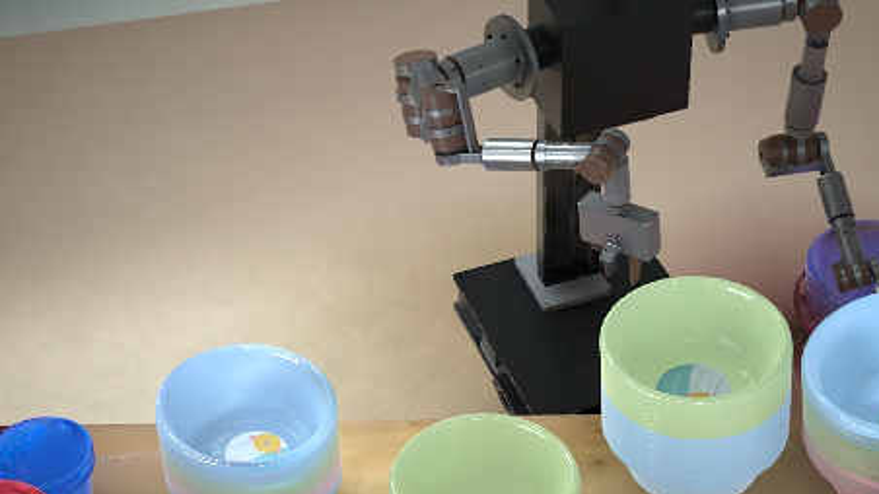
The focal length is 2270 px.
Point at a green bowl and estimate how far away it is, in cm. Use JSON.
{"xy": [654, 337], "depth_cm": 425.2}
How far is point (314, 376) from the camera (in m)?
4.122
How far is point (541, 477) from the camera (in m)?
4.218
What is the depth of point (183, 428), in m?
4.123
